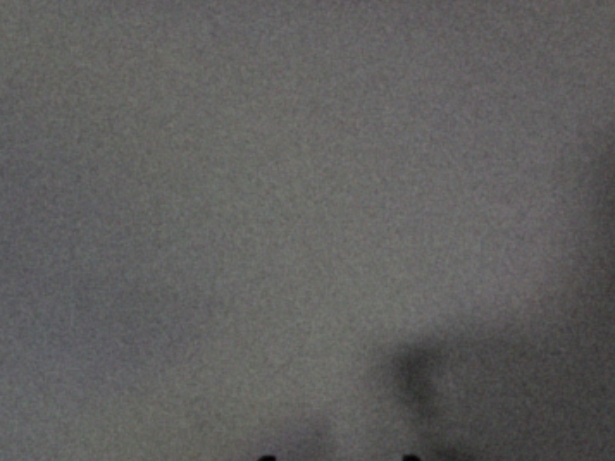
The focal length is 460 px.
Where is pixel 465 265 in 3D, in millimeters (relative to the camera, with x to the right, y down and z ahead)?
(57, 13, 159)

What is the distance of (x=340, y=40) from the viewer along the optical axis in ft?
0.487

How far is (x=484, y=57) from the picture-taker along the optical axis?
147 millimetres

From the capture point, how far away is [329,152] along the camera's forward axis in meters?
0.155

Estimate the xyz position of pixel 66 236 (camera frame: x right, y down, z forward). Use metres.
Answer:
(-0.081, 0.003, 0.165)

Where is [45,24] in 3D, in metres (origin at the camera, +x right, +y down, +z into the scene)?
(-0.078, -0.061, 0.153)

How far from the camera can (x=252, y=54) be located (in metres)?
0.151

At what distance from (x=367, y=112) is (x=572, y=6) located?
0.069 meters

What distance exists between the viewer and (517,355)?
164mm

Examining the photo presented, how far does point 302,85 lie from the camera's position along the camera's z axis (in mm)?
151

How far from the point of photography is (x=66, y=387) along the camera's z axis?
6.94 inches

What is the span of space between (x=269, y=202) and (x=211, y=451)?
10.3 centimetres

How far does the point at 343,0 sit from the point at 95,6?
0.243ft

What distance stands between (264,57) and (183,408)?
12.9 cm

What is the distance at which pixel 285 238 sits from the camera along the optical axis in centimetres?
16.1

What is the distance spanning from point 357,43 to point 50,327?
145 millimetres

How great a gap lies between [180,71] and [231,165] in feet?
0.105

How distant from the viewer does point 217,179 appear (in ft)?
0.520
